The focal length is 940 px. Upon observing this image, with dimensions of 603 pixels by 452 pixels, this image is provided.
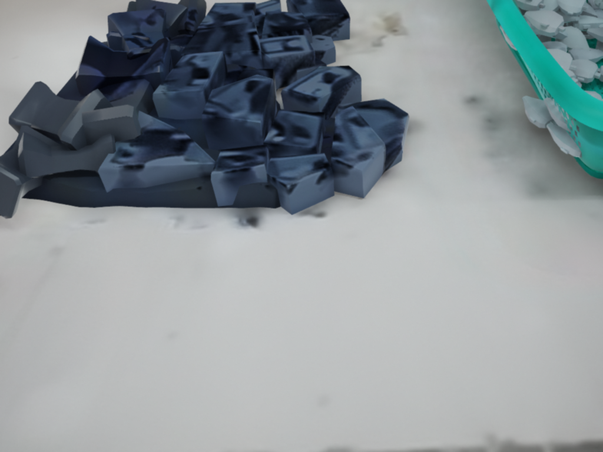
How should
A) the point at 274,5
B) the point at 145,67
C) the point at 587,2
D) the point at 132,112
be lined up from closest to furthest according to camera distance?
the point at 132,112
the point at 145,67
the point at 274,5
the point at 587,2

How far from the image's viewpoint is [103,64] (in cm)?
46.9

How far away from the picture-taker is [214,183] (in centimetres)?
43.0

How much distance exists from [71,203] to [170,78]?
0.260 feet

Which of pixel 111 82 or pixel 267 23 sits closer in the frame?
pixel 111 82

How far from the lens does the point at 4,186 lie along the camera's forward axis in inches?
16.34

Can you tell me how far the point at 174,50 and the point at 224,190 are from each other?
3.53 inches

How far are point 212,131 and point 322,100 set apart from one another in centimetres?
6.2

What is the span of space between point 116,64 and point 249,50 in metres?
0.07

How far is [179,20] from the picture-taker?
1.709 feet

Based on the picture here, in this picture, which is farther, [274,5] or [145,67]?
[274,5]

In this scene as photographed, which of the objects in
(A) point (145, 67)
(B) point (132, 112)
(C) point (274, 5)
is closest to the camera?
(B) point (132, 112)

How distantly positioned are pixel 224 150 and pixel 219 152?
0.064ft

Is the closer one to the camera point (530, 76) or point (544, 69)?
point (544, 69)

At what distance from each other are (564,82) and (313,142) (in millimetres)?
119

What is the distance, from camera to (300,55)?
50.5cm

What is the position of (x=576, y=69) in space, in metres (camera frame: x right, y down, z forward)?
(0.147, -0.084, 0.504)

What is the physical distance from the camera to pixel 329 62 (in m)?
0.53

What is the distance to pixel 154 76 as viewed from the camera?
462 millimetres

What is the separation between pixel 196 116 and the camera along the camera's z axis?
0.47 metres

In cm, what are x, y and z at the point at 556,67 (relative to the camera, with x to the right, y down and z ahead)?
(11.7, -7.2, 43.0)

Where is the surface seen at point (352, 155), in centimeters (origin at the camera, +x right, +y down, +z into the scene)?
(2.4, -3.3, 43.9)

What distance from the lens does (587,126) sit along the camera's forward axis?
42.9 cm
